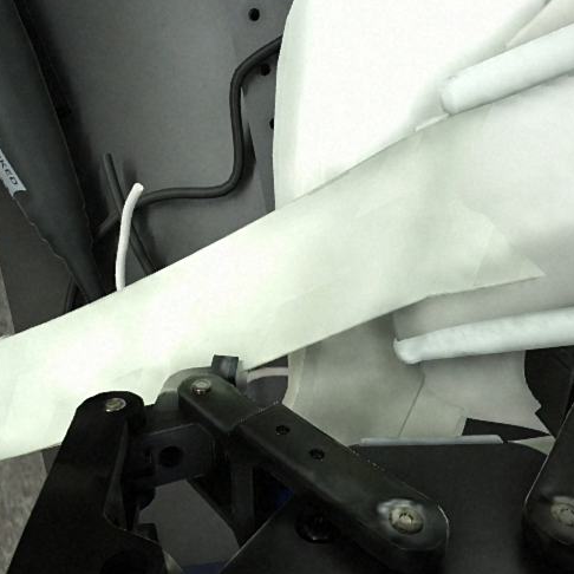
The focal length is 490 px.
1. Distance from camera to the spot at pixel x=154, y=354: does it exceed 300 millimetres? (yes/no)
No
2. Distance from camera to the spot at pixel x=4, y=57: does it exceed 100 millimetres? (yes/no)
Yes
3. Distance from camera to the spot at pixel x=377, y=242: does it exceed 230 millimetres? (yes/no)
No
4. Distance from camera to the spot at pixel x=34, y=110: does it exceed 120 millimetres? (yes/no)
Yes
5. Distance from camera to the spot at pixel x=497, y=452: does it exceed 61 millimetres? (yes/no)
Yes
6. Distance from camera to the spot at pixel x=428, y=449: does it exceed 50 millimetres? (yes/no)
Yes
